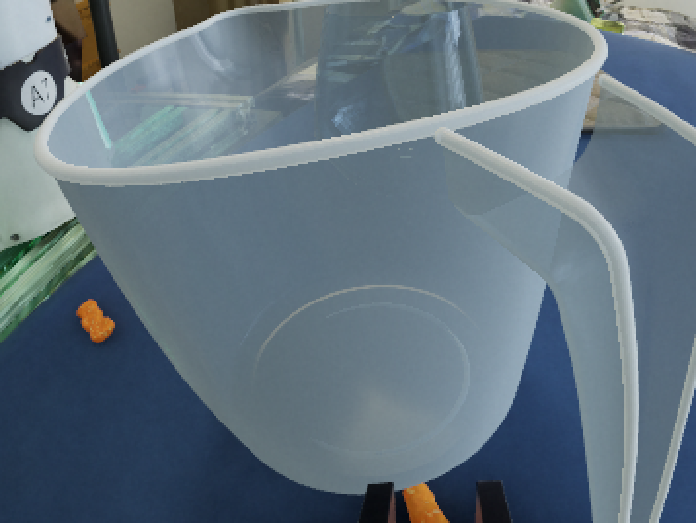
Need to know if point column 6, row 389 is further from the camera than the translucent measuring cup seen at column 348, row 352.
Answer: Yes.
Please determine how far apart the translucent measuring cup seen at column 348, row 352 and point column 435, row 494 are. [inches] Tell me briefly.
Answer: They're about 3.2 inches apart.
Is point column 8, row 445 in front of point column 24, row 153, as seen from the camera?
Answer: Yes.
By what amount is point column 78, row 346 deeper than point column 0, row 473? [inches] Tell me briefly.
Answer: Around 2.0 inches, I think.
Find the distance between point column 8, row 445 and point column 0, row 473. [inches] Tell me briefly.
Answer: About 0.5 inches.
